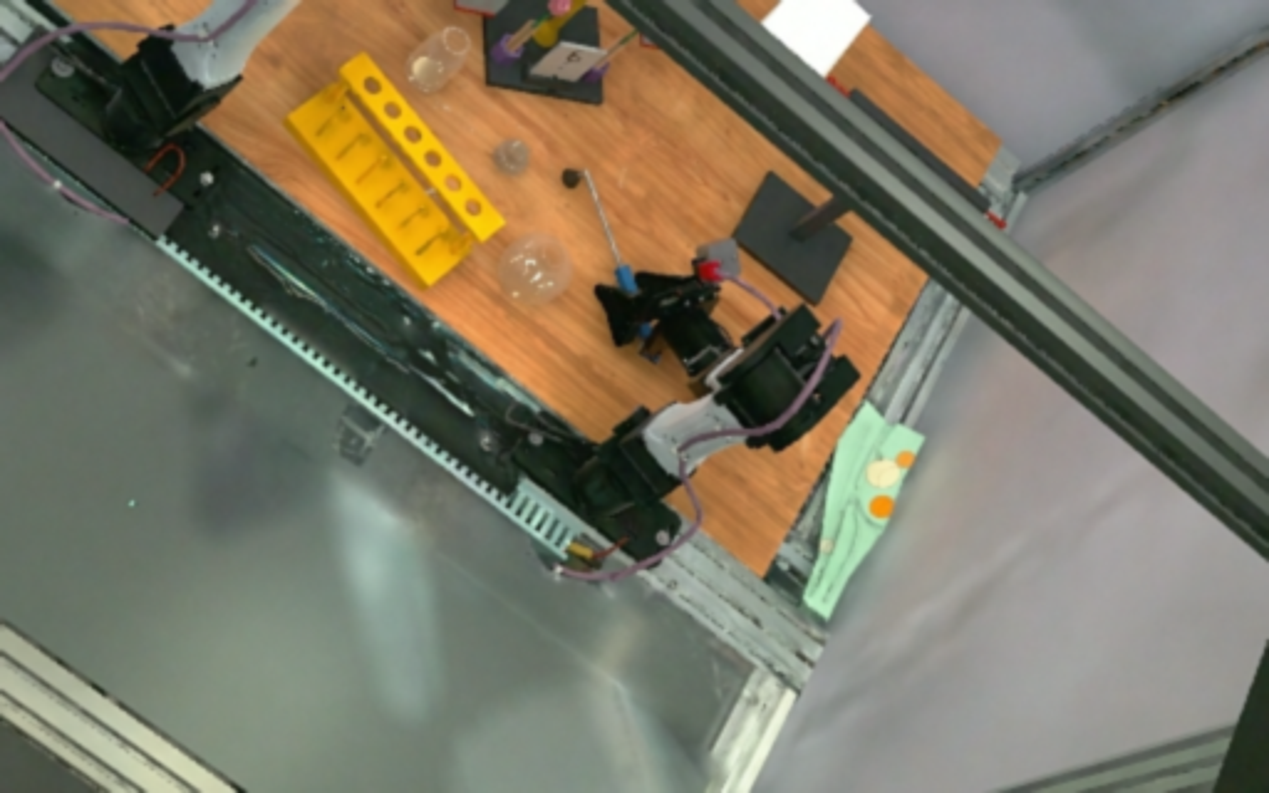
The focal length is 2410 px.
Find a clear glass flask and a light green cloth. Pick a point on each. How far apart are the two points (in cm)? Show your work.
Clear glass flask: at (546, 271), depth ≈ 254.9 cm
Light green cloth: at (846, 509), depth ≈ 270.6 cm
Offset in the image plane ≈ 42.1 cm
Depth offset = 270.6 - 254.9 = 15.7 cm
Straight-line distance = √(offset in the image plane² + depth offset²) = √(42.1² + 15.7²) = 44.9 cm
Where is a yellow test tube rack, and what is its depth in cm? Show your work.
Position in the image: (432, 234)
Edge pixels: (324, 89), (464, 257)
Apparent size = √((464 - 324)² + (257 - 89)²) = 219 px
True size ≈ 22.8 cm
Distance from the camera = focal length · true size / apparent size = 2410 · 22.8 / 219 = 250.9 cm
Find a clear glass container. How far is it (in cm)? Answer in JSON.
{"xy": [447, 45], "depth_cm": 255.0}
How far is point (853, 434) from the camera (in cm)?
275.2
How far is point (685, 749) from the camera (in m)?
2.521
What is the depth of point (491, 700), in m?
2.428
